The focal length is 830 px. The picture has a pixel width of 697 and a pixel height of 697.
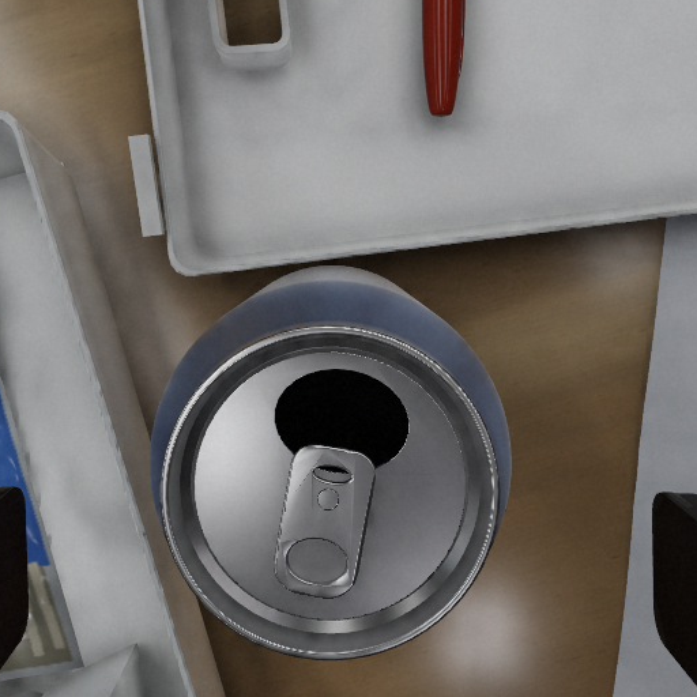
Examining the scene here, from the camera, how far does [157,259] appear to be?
24.8 centimetres

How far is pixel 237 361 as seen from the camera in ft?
0.426

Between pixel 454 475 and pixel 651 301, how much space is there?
142 mm

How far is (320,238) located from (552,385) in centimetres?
8.4

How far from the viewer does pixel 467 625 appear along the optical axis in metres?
0.265

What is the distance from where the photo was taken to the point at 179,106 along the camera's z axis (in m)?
0.238

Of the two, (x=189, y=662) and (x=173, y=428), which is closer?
(x=173, y=428)

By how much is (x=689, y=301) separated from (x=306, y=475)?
16.3 centimetres

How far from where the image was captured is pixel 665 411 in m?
0.255

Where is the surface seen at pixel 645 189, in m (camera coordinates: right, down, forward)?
(0.088, -0.047, 0.243)

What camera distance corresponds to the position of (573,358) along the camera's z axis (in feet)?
0.835

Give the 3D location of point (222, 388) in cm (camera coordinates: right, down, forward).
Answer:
(-2.1, 0.6, 13.5)

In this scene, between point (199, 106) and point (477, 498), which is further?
point (199, 106)

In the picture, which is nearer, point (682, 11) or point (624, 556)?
point (682, 11)

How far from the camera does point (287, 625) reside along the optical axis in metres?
0.140

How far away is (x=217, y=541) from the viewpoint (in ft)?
0.453

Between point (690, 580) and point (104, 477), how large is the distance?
187 millimetres

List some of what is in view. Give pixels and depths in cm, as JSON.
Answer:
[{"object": "drink can", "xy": [354, 398], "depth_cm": 13.6}]
